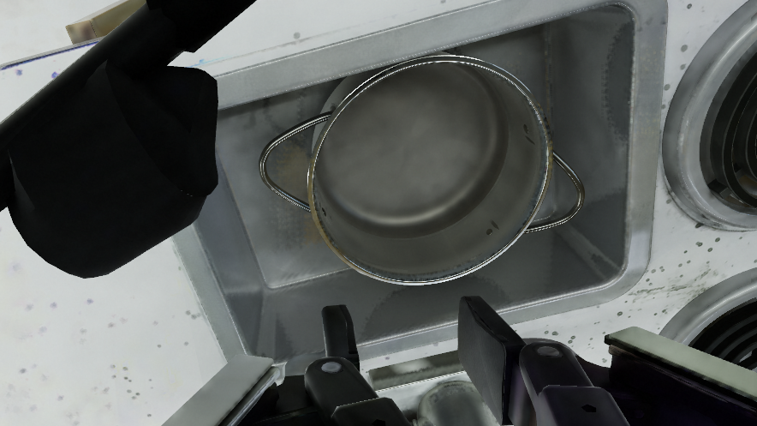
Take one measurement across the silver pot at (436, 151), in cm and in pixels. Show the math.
Real size ≈ 12.8 cm
Opposite edges: (315, 225), (540, 104)
Size in pixels = √((540 − 315)² + (225 − 104)²) = 255 px
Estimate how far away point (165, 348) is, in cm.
32.1
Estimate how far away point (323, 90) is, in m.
0.320
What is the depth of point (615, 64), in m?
0.268
